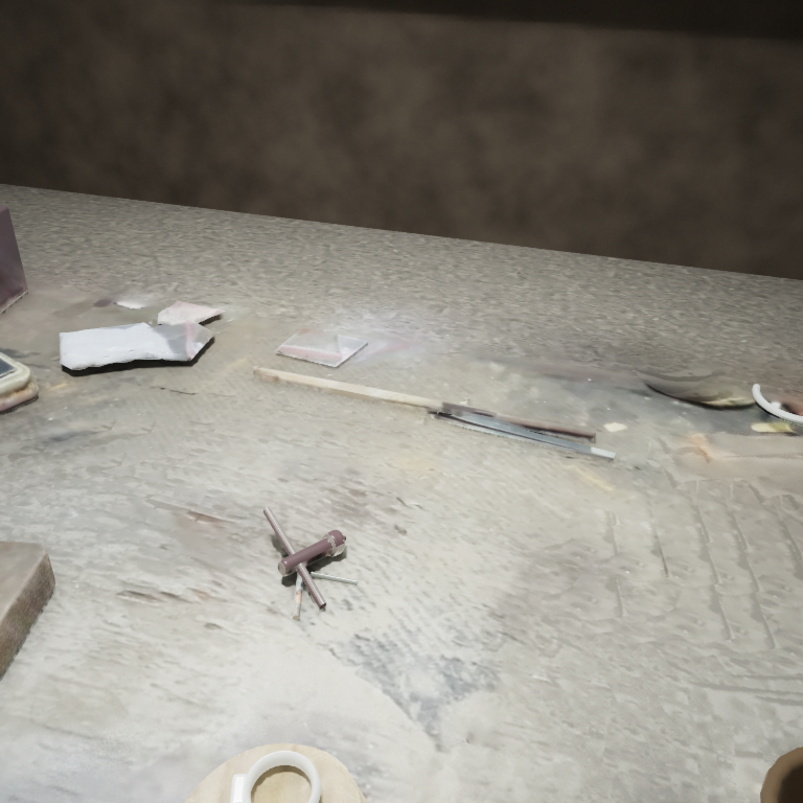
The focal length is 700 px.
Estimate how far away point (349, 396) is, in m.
0.439
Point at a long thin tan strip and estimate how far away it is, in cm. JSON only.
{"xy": [374, 394], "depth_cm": 43.6}
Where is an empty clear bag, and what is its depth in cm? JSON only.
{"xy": [338, 350], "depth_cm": 48.4}
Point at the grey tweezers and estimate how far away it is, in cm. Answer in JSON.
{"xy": [484, 425], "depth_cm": 41.6}
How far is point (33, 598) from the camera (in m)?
0.283
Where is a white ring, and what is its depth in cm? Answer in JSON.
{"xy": [238, 789], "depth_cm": 19.0}
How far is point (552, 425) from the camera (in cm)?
41.8
